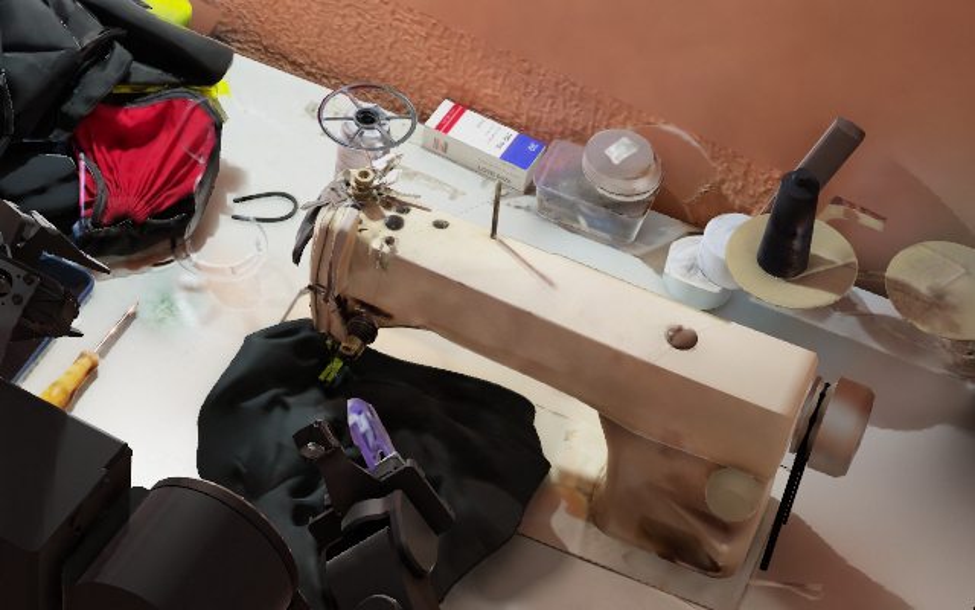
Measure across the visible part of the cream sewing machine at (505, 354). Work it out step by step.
Actual span ≈ 49.0 cm
Edges: (310, 247), (790, 510)
Span in pixels = √((790 - 310)² + (510 - 247)²) = 547 px
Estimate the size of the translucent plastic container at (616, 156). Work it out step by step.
Actual span ≈ 7.7 cm
Edges: (593, 135), (651, 193)
Span in pixels = √((651 - 593)² + (193 - 135)²) = 82 px
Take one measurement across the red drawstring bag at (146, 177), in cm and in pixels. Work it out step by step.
Actual span ≈ 14.9 cm
Edges: (143, 93), (149, 254)
Span in pixels = √((149 - 143)² + (254 - 93)²) = 161 px
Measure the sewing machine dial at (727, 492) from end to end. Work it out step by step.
Actual span ≈ 4.5 cm
Edges: (708, 483), (757, 507)
Span in pixels = √((757 - 708)² + (507 - 483)²) = 55 px
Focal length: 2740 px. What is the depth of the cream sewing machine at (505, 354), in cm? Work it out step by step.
Depth = focal length × actual span / span in pixels = 2740 × 49.0 / 547 = 245.4 cm
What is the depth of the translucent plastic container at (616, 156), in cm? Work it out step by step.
Depth = focal length × actual span / span in pixels = 2740 × 7.7 / 82 = 257.3 cm
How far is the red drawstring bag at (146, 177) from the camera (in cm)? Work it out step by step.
Depth = focal length × actual span / span in pixels = 2740 × 14.9 / 161 = 253.6 cm
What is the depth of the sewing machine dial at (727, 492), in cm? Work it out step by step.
Depth = focal length × actual span / span in pixels = 2740 × 4.5 / 55 = 224.2 cm
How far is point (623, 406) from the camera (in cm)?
228.0
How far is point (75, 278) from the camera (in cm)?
248.8
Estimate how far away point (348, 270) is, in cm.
230.6
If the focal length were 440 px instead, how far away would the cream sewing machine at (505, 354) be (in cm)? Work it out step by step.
Depth = focal length × actual span / span in pixels = 440 × 49.0 / 547 = 39.4 cm
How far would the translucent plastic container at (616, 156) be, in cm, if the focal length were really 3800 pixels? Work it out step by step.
Depth = focal length × actual span / span in pixels = 3800 × 7.7 / 82 = 356.8 cm
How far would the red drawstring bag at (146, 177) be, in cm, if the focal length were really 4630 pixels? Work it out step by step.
Depth = focal length × actual span / span in pixels = 4630 × 14.9 / 161 = 428.5 cm
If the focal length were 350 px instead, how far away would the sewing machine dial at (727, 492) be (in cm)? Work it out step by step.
Depth = focal length × actual span / span in pixels = 350 × 4.5 / 55 = 28.6 cm
